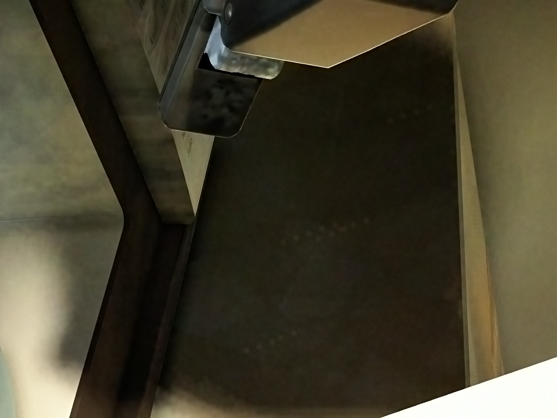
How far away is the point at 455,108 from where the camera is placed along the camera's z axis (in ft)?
2.531

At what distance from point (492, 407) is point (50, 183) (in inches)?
17.35

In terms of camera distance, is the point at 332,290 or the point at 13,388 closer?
the point at 13,388

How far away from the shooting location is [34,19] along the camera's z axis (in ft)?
1.898

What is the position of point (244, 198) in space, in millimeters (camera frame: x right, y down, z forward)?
(-21, -6, 754)

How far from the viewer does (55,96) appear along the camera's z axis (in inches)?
24.15

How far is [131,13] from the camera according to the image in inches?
23.99

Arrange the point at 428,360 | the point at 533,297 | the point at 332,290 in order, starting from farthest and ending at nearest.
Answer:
the point at 533,297
the point at 332,290
the point at 428,360

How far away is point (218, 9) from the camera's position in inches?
11.43

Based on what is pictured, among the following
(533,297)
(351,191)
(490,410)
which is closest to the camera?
(490,410)

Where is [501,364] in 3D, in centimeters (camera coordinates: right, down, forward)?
(19.5, 13.6, 109.1)

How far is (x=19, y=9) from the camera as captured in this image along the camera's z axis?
22.65 inches

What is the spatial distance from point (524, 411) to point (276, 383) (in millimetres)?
406

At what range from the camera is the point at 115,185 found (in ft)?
2.152

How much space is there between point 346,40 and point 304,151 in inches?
20.02

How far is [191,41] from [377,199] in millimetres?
432

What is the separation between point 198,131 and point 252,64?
0.034 meters

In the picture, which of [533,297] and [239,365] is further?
[533,297]

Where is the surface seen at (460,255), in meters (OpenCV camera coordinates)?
(0.101, 0.026, 0.692)

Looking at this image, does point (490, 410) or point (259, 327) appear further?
point (259, 327)

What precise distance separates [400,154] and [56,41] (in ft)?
0.804

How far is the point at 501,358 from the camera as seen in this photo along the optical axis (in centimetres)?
110.4

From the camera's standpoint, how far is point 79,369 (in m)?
0.609
